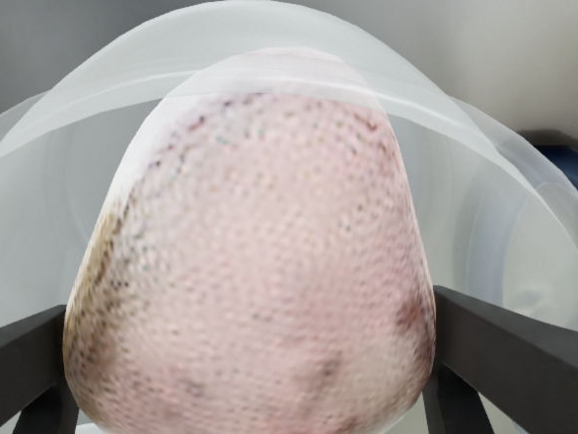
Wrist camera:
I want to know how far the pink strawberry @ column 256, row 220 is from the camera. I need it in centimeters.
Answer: Around 8.7cm.
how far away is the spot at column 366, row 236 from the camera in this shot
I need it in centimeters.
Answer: Around 9.1cm.
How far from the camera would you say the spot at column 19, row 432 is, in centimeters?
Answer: Around 10.8cm.
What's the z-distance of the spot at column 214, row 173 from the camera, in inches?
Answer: Around 3.4in.
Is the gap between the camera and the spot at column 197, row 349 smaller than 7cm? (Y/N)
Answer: N.
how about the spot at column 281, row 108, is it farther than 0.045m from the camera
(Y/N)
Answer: Y.
